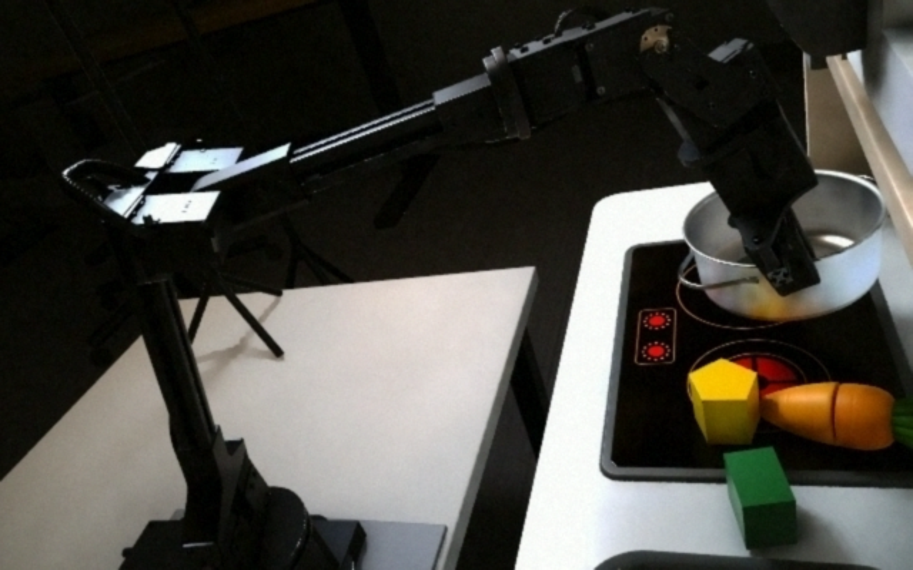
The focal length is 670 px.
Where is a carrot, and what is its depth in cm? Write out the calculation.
Pixel: (799, 403)
Opposite edges: (759, 412), (834, 413)
Size in pixels = √((834 − 759)² + (413 − 412)²) = 75 px
True size ≈ 4.5 cm
Distance = focal length × true size ÷ size in pixels = 670 × 4.5 ÷ 75 = 40.2 cm
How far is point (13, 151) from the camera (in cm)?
158.2
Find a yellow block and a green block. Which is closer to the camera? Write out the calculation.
Yellow block: at (731, 389), depth ≈ 41.3 cm
Green block: at (753, 472), depth ≈ 36.9 cm
Compare the depths: 36.9 < 41.3
Answer: green block
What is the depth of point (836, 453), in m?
0.402
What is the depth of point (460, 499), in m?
0.620
